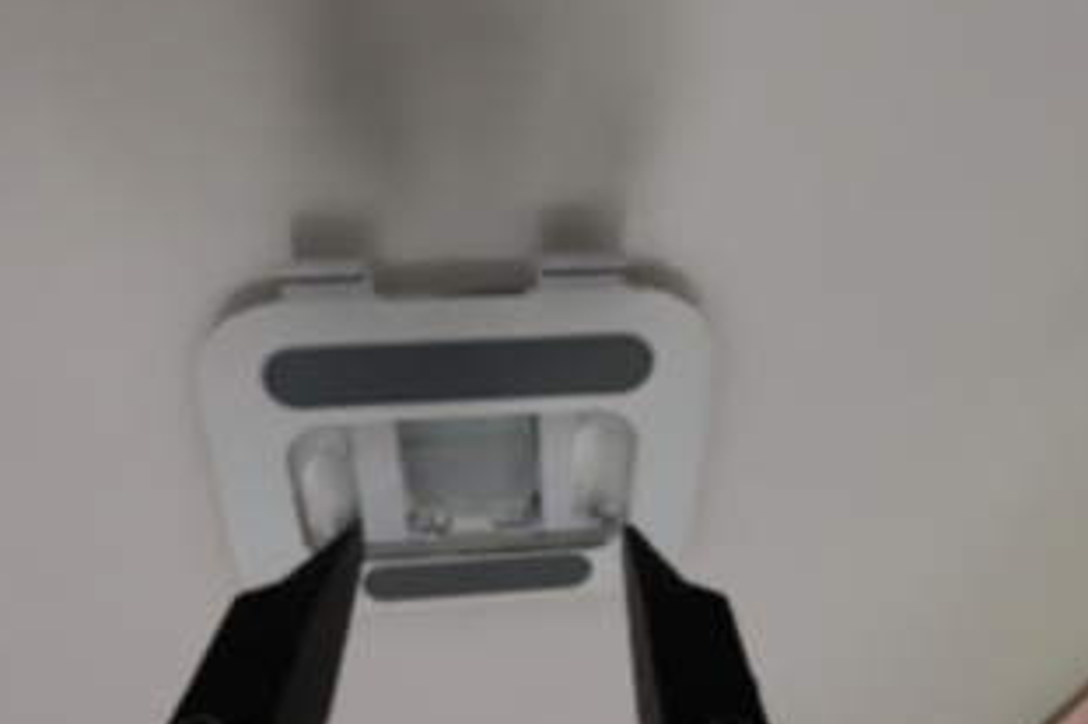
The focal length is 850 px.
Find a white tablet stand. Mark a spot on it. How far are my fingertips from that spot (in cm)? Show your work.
Where the fingertips would meet: pixel (495, 541), depth ~ 16.2 cm
White tablet stand: pixel (509, 396), depth ~ 25.8 cm
Ahead = object depth - fingertip depth = 25.8 - 16.2 = 9.6 cm
Right of the fingertips ~ -0.1 cm
Down from the fingertips ~ -2.8 cm
Distance = sqrt(ahead**2 + right**2 + down**2) = sqrt(9.6**2 + (-0.1)**2 + (-2.8)**2) = 10.0 cm
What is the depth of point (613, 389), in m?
0.260
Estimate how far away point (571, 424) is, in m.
0.272
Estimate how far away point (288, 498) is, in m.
0.269
